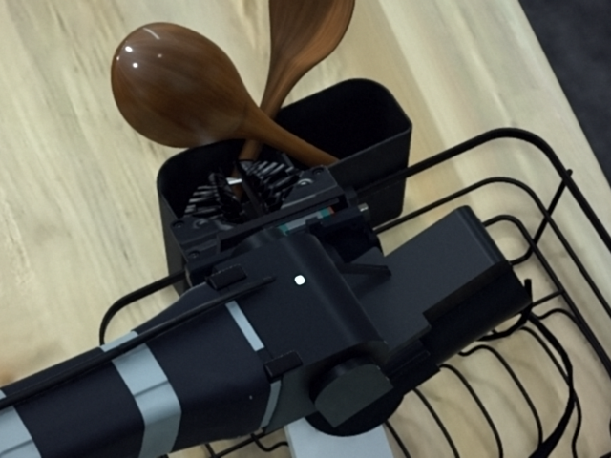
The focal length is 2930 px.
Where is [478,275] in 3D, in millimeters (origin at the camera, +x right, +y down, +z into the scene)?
(84, 22, 1423)

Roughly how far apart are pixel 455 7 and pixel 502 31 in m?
0.035

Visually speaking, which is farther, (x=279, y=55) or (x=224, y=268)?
(x=279, y=55)

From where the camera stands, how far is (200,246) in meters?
1.560

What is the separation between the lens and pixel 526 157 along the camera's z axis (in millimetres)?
1842

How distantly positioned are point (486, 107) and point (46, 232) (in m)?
0.291

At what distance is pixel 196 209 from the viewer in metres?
1.609

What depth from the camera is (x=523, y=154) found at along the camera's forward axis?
184.4 centimetres

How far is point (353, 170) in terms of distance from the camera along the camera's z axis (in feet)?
5.577

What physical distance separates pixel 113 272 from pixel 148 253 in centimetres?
2.5

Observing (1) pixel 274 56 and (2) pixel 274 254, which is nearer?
(2) pixel 274 254

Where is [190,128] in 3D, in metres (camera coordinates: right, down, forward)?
(-0.064, -0.056, 1.621)

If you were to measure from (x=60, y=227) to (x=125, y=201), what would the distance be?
4.4cm

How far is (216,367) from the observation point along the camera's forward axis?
134.8 centimetres

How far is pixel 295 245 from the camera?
1392 millimetres

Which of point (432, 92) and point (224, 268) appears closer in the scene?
point (224, 268)

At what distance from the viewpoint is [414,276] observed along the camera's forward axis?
4.691 feet

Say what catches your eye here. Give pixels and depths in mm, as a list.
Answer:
- brown wooden utensil (209, 98): 1617 mm
- black wire rack (458, 149): 1733 mm
